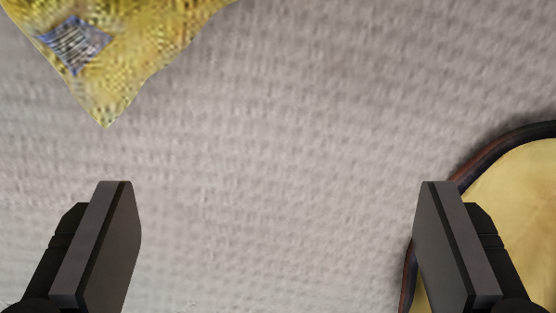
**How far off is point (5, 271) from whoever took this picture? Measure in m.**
Point (5, 271) sits about 0.310m away.

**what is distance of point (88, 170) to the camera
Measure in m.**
0.266m.

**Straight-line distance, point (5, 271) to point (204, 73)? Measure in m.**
approx 0.179m

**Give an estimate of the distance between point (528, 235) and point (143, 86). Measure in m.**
About 0.198m, straight-line.

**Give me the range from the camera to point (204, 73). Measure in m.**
0.235m from the camera.

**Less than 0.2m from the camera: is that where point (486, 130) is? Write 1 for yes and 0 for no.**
0

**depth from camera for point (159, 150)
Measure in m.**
Looks like 0.259m.

